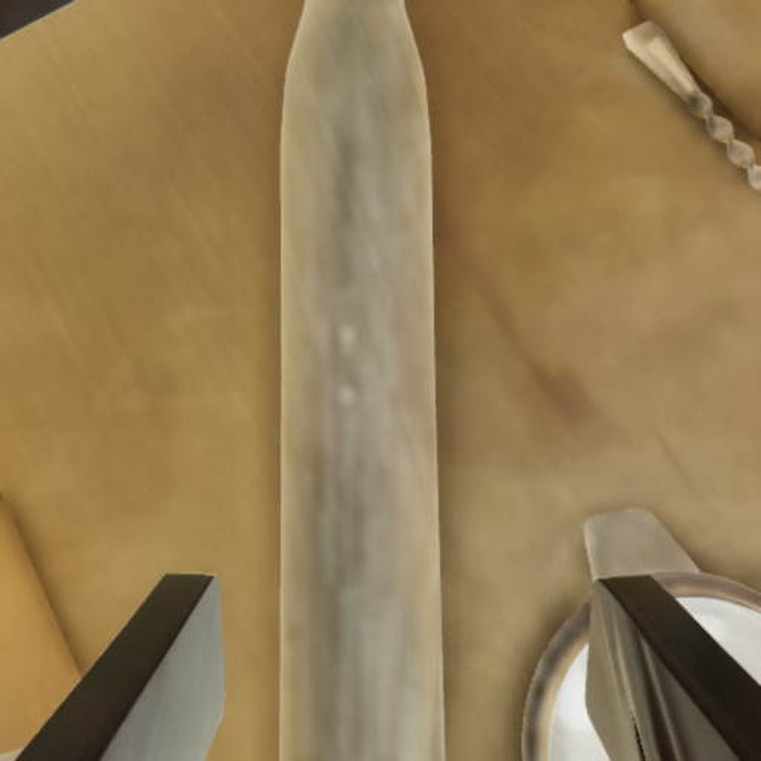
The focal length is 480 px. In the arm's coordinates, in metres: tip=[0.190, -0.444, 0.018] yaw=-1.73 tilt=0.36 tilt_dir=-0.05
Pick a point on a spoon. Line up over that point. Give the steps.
Spoon: pixel (648, 42)
Where the gripper would land: (404, 592)
Offset right in the image ≈ 0.077 m
Offset up in the image ≈ 0.155 m
Image right, in the arm's axes = (cos(yaw), sin(yaw)) = (cos(-1.73), sin(-1.73)) = (-0.159, -0.987)
Image up, in the arm's axes = (-sin(yaw), cos(yaw)) = (0.987, -0.159)
Move = offset right × image right + offset up × image up = 0.077 × (-0.159, -0.987) + 0.155 × (0.987, -0.159) = (0.141, -0.101) m
Goal = tip + move = (0.190, -0.444) + (0.141, -0.101) = (0.331, -0.545) m
Length of the move = √(0.141² + (-0.101)²) = 0.173 m
Lined up already (within 0.02 m)? 0.173 ≥ 0.02, so no
